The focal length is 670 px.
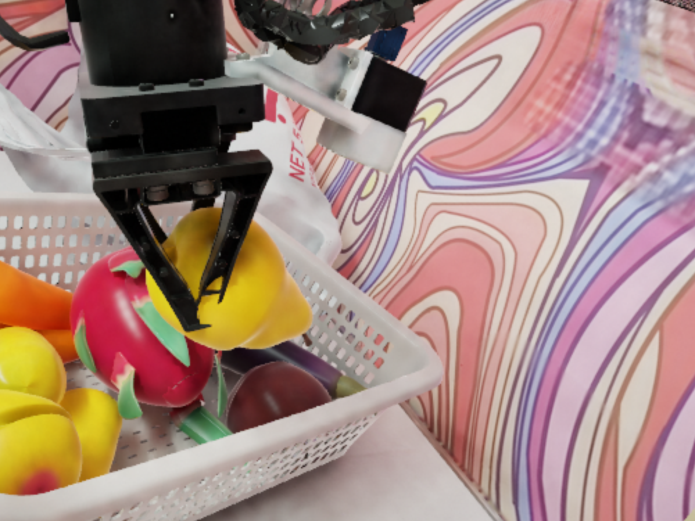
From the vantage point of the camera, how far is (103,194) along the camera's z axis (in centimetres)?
24.4

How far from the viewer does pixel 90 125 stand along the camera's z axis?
0.232 metres

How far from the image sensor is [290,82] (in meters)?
0.278

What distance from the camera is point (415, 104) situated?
0.310m

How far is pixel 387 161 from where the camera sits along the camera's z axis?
0.314m

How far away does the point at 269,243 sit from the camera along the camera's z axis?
305 mm

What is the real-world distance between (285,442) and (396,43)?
197 millimetres

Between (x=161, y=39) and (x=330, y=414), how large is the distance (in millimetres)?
211

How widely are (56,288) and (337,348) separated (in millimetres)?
213

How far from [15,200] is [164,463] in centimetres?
24.9

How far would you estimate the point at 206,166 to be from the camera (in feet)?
0.818

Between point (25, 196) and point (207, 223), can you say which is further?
point (25, 196)

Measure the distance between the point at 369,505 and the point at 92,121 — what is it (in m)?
0.348

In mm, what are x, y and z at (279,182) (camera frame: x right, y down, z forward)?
(-68, -77, 667)

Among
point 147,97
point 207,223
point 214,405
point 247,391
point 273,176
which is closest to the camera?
point 147,97

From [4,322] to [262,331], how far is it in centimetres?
21.7

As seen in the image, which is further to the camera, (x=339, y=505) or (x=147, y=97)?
(x=339, y=505)

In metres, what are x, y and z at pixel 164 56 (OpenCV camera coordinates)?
(-0.068, -0.076, 0.253)

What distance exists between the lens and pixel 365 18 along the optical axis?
24.1 centimetres

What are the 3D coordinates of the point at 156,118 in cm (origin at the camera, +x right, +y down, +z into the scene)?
(-6.8, -5.0, 23.8)

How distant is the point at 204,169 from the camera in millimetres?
249

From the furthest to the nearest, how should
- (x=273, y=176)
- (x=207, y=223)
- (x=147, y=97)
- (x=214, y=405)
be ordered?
(x=273, y=176)
(x=214, y=405)
(x=207, y=223)
(x=147, y=97)

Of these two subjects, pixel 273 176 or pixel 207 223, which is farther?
pixel 273 176
